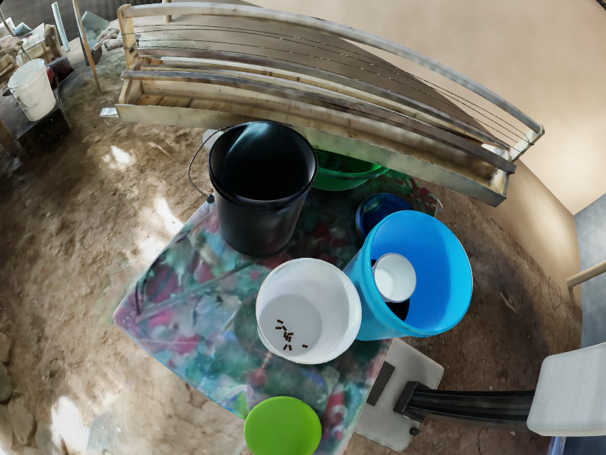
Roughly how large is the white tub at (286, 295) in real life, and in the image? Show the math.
Physical size ≈ 13.9 cm
Edge pixels: (308, 257), (308, 364)
Apparent size = 364 - 257 = 107 px
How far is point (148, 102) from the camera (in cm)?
49.0
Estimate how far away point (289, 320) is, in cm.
47.3
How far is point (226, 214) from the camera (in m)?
0.398
